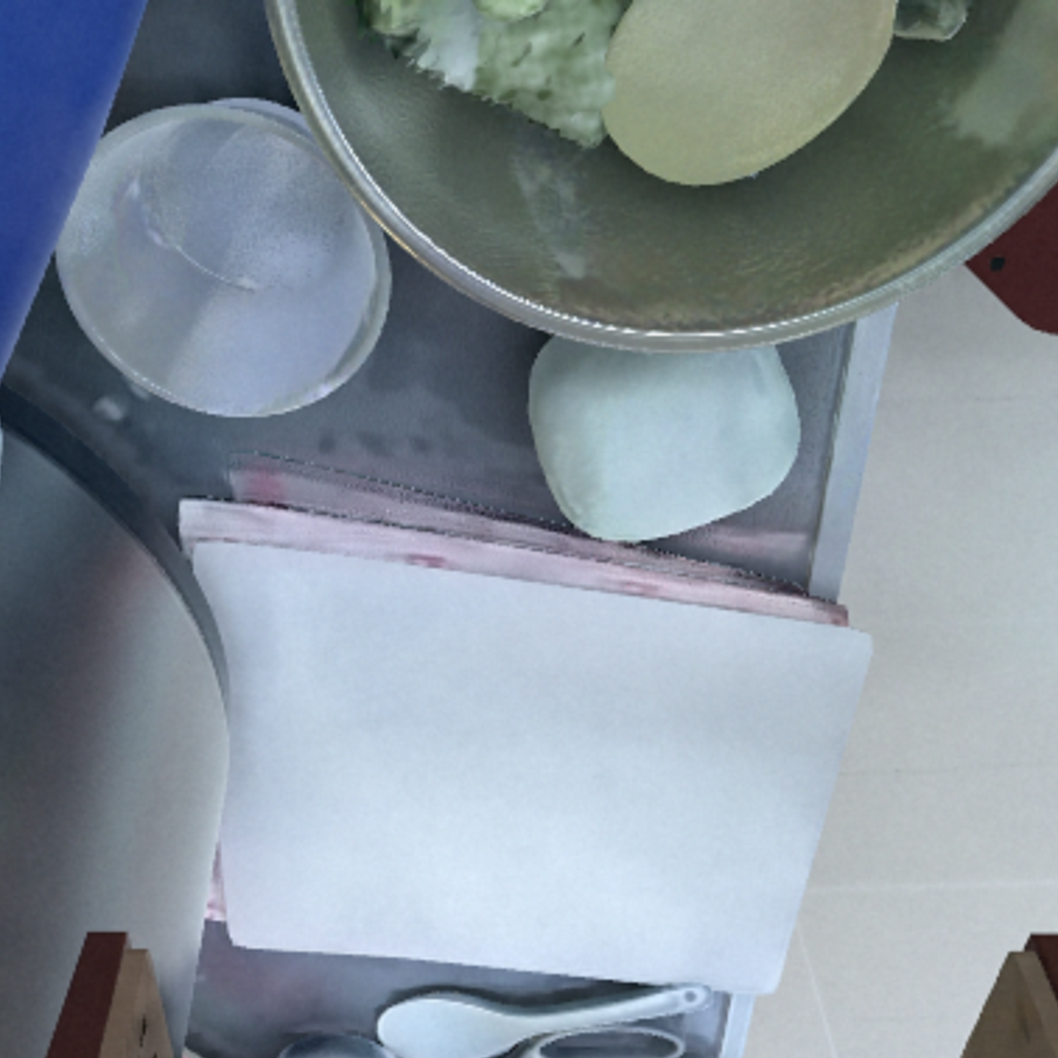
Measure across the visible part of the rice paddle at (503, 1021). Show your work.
Real size ≈ 18.4 cm
Edge pixels: (378, 1035), (713, 998)
Size in the image = √((713 − 378)² + (1035 − 998)²) = 337 px
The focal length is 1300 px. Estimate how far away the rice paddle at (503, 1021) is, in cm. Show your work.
Depth = focal length × real size / size in the image = 1300 × 18.4 / 337 = 71.0 cm
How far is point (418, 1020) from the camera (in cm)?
70.3
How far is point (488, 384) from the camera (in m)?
0.470
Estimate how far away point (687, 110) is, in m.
0.369
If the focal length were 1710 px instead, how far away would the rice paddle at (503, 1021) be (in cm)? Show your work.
Depth = focal length × real size / size in the image = 1710 × 18.4 / 337 = 93.4 cm
